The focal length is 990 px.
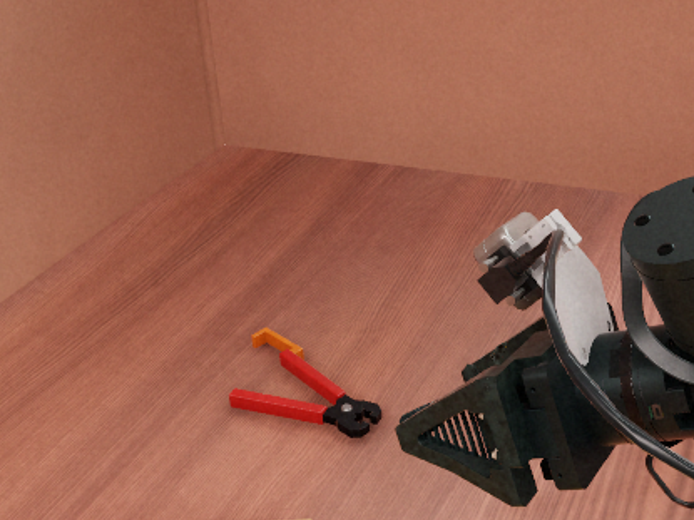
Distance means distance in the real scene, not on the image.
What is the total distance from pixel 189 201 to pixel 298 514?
1.756 feet

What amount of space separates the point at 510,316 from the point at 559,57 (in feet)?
1.06

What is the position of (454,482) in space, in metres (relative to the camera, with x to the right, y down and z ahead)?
(0.079, 0.164, 0.731)

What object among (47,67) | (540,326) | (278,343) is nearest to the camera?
(540,326)

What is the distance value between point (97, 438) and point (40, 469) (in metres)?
0.05

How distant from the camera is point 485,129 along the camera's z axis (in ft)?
3.77

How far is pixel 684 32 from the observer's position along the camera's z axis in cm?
100.8

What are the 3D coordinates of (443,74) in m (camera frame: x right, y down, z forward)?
(0.111, -0.212, 1.133)

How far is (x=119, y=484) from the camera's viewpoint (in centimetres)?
75.1

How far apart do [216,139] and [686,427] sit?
907 mm

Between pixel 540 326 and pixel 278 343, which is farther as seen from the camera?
pixel 278 343

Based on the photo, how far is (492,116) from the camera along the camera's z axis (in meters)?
1.14

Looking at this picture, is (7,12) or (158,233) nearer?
(7,12)

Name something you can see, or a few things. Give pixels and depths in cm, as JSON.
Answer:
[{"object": "crimper", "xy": [347, 418], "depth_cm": 78.4}]

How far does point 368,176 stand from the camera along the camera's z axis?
3.910 ft

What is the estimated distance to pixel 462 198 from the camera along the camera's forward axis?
44.40 inches

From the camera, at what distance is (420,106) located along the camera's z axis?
1.17 m

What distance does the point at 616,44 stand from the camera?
1.04 meters
